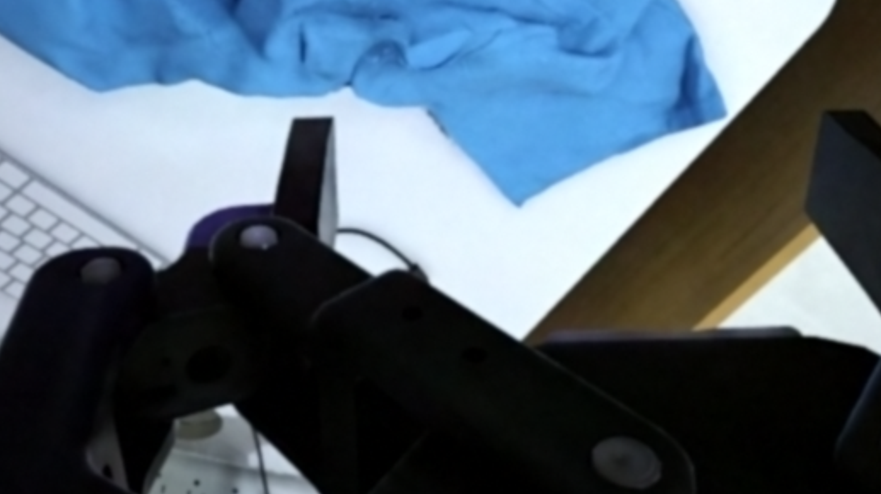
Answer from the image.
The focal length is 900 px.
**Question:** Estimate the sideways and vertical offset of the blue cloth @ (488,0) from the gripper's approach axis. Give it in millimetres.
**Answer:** 18 mm to the right and 90 mm down

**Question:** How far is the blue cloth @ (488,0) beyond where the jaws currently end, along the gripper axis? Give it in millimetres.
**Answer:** 375 mm

